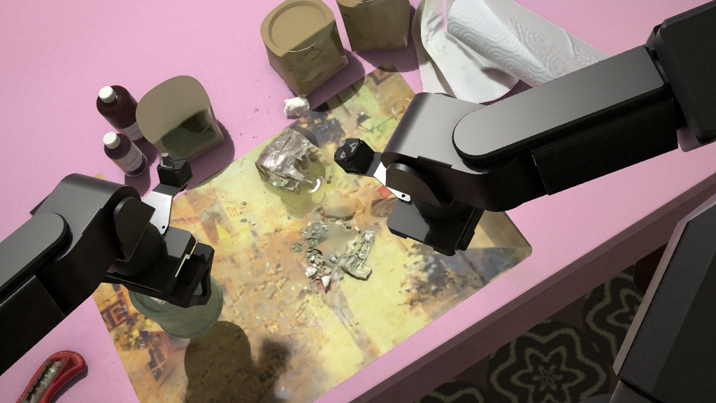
**The small dark purple bottle at pixel x=125, y=156 and the olive-tan tapered block at pixel x=304, y=26: distance?**
That's roughly 28.3 cm.

**please estimate depth for the small white chunk at pixel x=296, y=107**
It's about 111.0 cm away.

**Check if the surface at x=663, y=280 is closer to camera than the surface at x=493, y=66. Return a boolean.**
true

